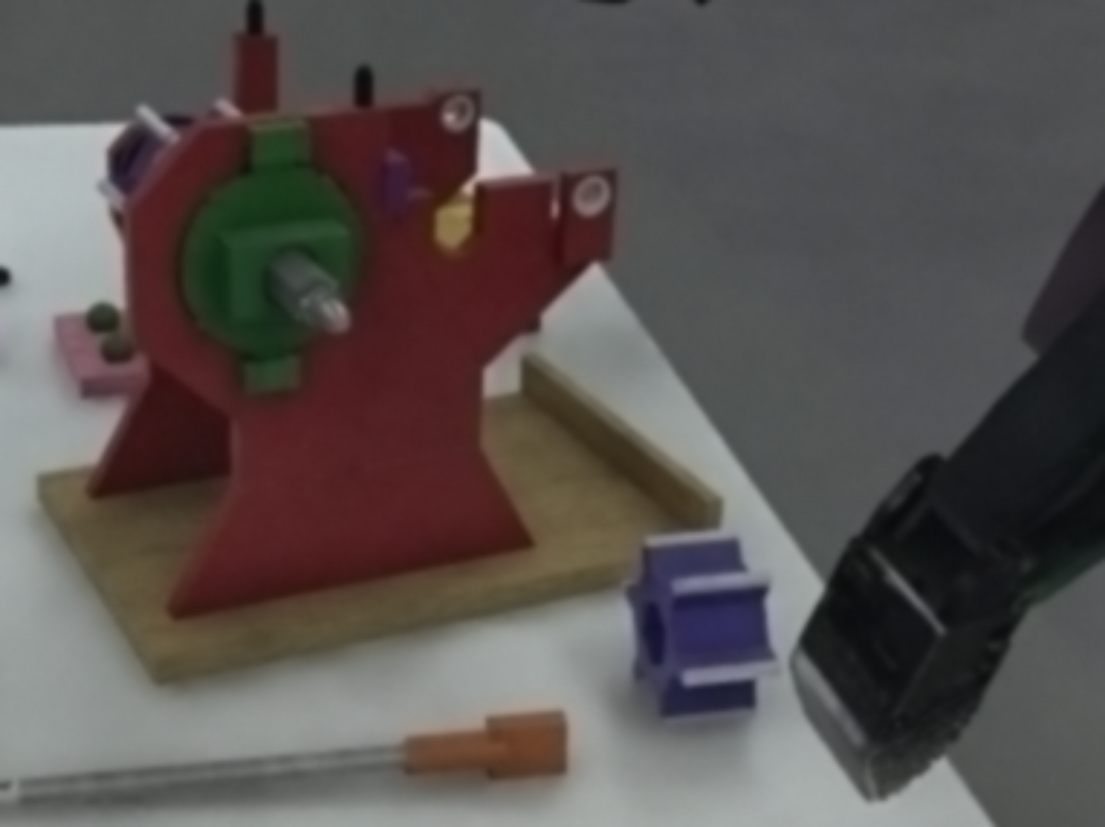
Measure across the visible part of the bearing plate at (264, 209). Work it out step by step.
Actual size ≈ 7.2 cm
Edges: (200, 326), (338, 188)
Size in the image = √((338 - 200)² + (326 - 188)²) = 195 px
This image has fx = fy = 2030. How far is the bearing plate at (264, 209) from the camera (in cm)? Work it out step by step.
Distance from the camera = focal length × actual size / size in the image = 2030 × 7.2 / 195 = 75.0 cm
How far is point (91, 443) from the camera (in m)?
0.975
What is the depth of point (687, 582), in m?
0.735
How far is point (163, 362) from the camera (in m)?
0.751
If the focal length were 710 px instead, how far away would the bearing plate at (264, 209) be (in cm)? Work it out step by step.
Distance from the camera = focal length × actual size / size in the image = 710 × 7.2 / 195 = 26.2 cm
